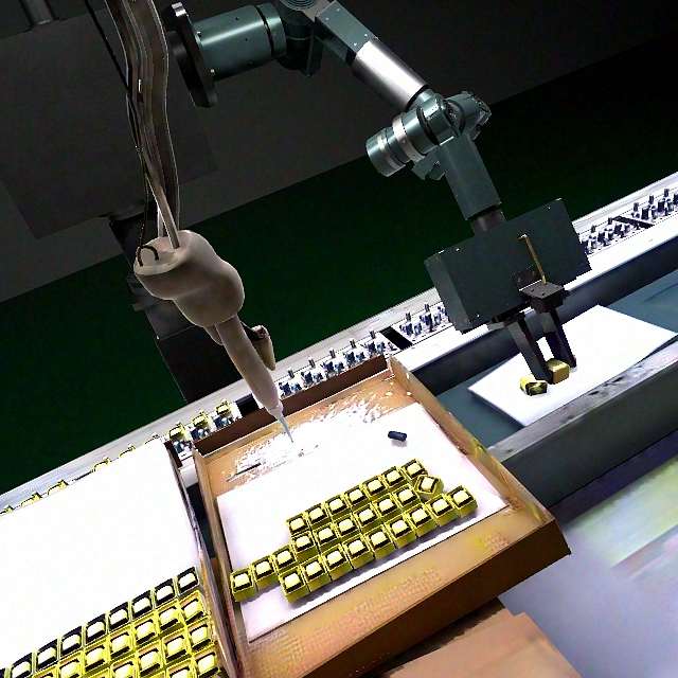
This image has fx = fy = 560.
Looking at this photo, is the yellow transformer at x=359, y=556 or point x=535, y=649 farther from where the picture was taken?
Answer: yellow transformer at x=359, y=556
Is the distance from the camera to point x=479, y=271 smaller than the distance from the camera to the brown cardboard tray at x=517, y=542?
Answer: No
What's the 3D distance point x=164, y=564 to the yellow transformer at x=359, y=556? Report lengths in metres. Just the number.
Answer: 0.189
